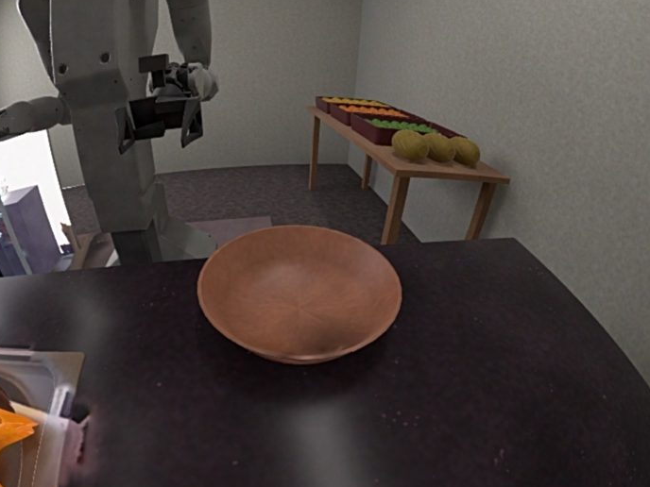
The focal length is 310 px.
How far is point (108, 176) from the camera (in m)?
0.717
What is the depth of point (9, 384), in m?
0.198
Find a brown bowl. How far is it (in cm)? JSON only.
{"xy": [346, 278], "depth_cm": 33.2}
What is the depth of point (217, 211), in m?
2.290
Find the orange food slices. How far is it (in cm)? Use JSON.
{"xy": [17, 428], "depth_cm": 15.2}
